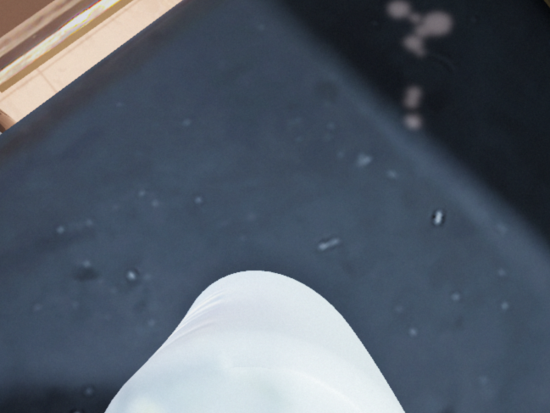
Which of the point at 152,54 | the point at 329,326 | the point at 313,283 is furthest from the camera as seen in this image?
the point at 152,54

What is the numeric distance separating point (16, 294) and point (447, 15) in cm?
15.9

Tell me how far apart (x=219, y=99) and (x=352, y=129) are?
4.3 centimetres

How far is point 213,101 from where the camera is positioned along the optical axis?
209 millimetres

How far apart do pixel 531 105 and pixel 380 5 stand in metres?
0.058

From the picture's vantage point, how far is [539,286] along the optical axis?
0.189 meters

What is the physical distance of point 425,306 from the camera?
0.190 meters

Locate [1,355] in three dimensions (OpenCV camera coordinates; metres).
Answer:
(-0.079, 0.043, 0.195)

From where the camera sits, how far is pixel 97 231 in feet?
0.662

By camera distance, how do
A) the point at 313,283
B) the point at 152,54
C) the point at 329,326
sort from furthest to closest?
the point at 152,54
the point at 313,283
the point at 329,326

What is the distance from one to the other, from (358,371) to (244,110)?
122mm

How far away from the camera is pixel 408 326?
18.9cm

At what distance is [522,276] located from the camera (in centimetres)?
19.0

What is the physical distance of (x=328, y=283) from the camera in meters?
0.193

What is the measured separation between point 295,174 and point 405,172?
1.34 inches

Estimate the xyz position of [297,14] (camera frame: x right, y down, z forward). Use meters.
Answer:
(0.008, -0.062, 0.213)

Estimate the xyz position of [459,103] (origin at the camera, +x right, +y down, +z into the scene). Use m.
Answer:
(0.058, -0.032, 0.203)

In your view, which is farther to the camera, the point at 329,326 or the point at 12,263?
the point at 12,263

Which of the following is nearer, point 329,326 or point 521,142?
point 329,326

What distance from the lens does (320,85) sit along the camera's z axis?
0.207 meters

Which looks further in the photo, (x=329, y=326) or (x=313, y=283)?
(x=313, y=283)

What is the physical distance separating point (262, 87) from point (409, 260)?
0.071 metres

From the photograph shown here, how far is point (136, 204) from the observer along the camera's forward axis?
0.665 feet
